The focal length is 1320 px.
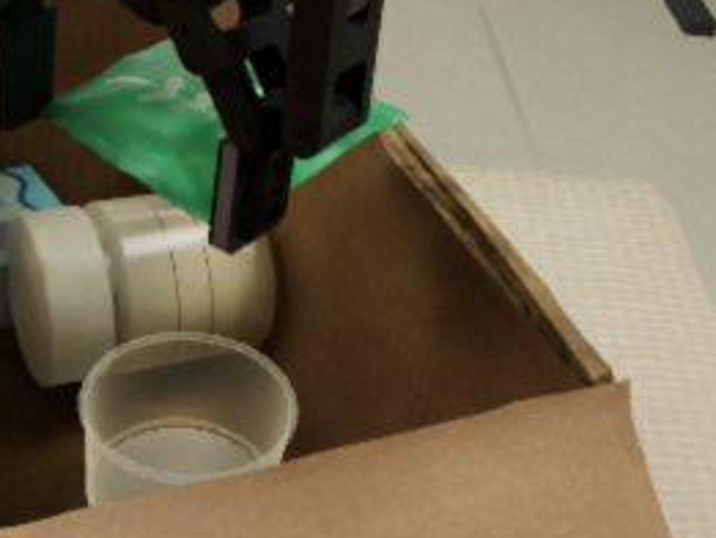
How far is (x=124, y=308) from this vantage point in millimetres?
561

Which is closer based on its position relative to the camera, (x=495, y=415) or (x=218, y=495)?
(x=218, y=495)

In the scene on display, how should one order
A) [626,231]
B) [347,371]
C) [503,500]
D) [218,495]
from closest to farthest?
[218,495]
[503,500]
[347,371]
[626,231]

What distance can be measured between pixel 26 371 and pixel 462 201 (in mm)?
243

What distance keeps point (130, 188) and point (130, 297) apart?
15.2cm

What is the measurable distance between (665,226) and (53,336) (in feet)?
1.30

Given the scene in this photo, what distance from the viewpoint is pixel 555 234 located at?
2.515ft

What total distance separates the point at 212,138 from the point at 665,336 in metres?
0.36

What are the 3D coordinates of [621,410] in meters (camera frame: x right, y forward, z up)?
(0.078, 0.387, -0.042)

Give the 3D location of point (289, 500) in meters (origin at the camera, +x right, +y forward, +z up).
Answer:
(-0.017, 0.336, -0.058)

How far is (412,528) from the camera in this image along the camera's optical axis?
34.5cm

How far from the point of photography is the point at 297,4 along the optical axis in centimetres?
32.9

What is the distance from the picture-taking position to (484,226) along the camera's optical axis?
1.471 feet

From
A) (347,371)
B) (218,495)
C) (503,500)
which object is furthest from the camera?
(347,371)

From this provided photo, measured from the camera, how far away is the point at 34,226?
559mm

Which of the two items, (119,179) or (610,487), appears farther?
(119,179)

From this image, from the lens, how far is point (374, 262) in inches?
20.58

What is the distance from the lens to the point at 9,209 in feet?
2.08

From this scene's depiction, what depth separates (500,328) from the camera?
0.44 metres

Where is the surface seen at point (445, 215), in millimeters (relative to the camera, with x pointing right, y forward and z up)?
(31, 466, 19)

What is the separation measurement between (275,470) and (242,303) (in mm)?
252

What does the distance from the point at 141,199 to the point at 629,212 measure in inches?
13.14
